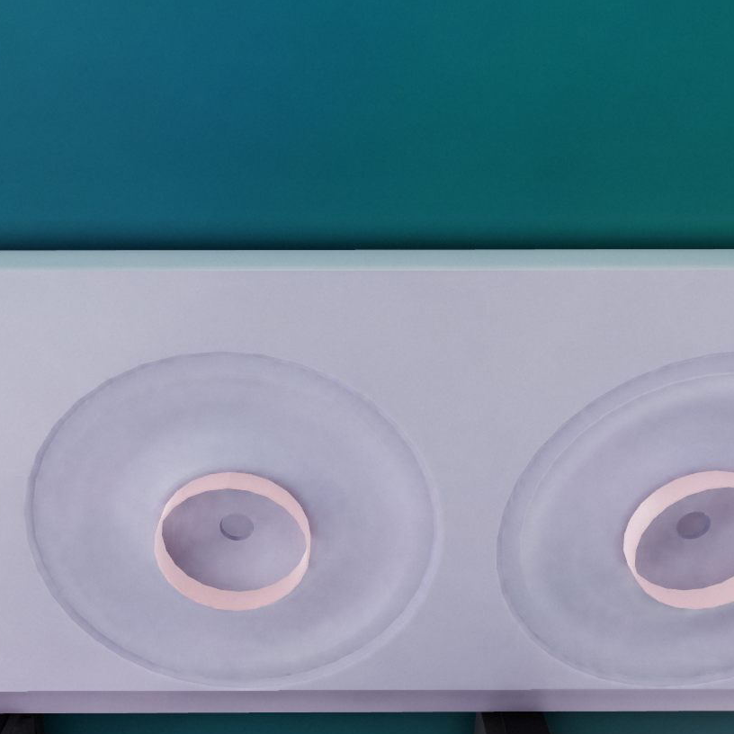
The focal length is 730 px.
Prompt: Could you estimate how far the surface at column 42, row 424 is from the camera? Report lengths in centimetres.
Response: 8.7 cm

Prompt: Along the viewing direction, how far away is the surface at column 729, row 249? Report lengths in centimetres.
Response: 8.9 cm

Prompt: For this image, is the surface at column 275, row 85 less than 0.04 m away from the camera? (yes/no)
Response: No

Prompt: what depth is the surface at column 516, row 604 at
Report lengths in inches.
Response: 4.1 in

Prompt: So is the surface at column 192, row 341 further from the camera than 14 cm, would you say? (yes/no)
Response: No

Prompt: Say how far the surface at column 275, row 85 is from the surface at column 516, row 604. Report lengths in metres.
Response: 0.075 m

